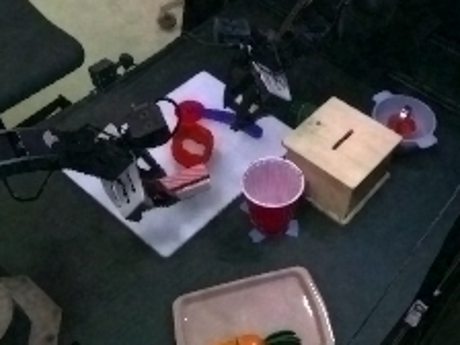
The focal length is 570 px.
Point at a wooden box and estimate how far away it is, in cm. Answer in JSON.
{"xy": [329, 163], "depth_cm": 92.5}
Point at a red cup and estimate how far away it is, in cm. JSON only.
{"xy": [261, 177], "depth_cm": 94.9}
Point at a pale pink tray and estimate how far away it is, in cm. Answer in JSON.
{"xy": [224, 311], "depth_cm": 87.0}
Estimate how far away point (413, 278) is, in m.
0.928
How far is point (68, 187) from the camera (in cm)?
100.0
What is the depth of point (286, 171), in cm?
93.5
